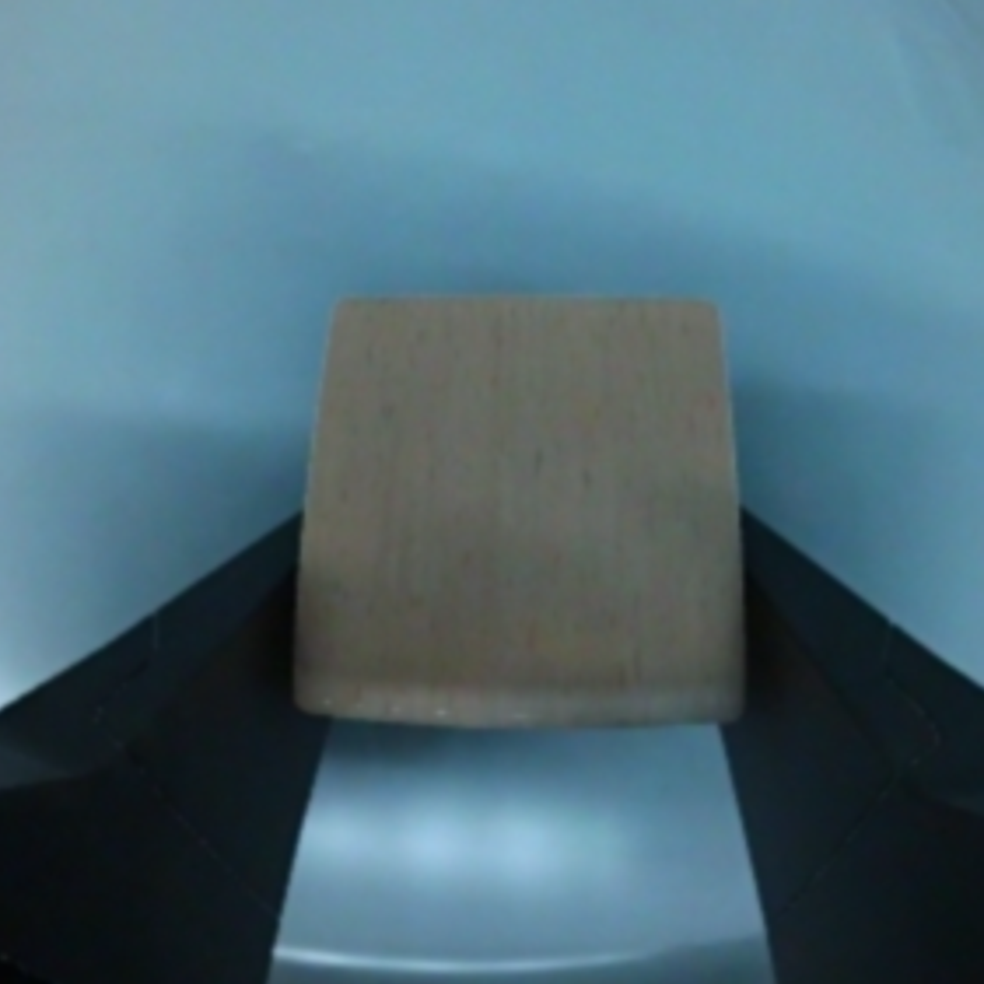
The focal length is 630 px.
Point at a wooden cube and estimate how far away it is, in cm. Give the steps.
Position in the image: (439, 583)
Edges: (305, 511), (738, 511)
Size in the image = 738 - 305 = 433 px
Physical size ≈ 4.4 cm
Depth = focal length * physical size / size in the image = 630 * 4.4 / 433 = 6.4 cm
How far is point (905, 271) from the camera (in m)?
0.154
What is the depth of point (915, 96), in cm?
17.8
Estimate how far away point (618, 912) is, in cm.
10.2
